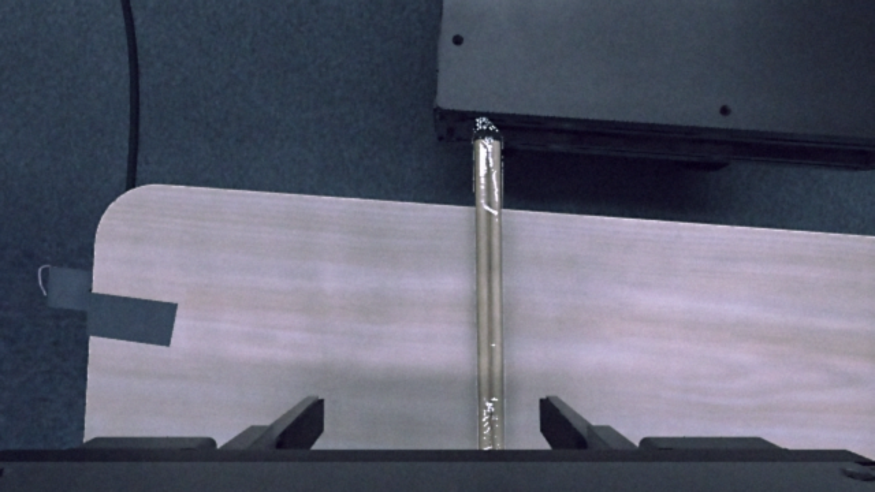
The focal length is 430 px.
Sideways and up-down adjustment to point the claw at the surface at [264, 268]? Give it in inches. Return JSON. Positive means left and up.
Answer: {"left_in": 2.9, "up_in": 2.2}
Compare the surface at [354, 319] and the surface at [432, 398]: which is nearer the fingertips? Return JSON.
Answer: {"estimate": "surface at [432, 398]"}
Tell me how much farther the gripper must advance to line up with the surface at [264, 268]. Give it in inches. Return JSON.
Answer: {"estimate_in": 0.8}
